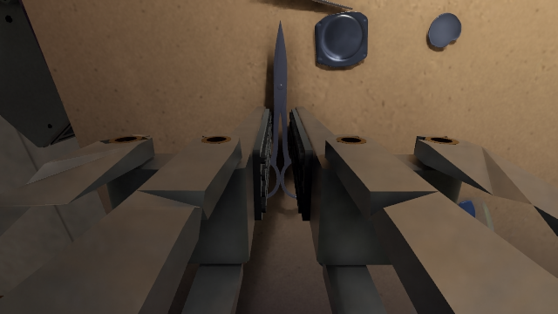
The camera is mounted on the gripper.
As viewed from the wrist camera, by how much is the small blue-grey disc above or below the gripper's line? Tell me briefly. It's 4.9 centimetres up.
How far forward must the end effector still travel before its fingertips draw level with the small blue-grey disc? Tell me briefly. Roughly 0.9 centimetres ahead of the tips.
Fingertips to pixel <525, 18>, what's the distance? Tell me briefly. About 13.1 centimetres straight-line.
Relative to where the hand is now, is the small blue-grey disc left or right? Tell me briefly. I'm going with right.
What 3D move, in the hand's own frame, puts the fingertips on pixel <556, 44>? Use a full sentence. Move the gripper 13.8 centimetres to the right, 4.1 centimetres up and 1.1 centimetres forward.
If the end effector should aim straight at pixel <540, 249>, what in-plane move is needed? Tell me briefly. Just 16.9 centimetres to the right and 8.3 centimetres down.
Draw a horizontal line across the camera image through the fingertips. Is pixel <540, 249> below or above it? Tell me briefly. In the camera image, pixel <540, 249> is below the fingertips.
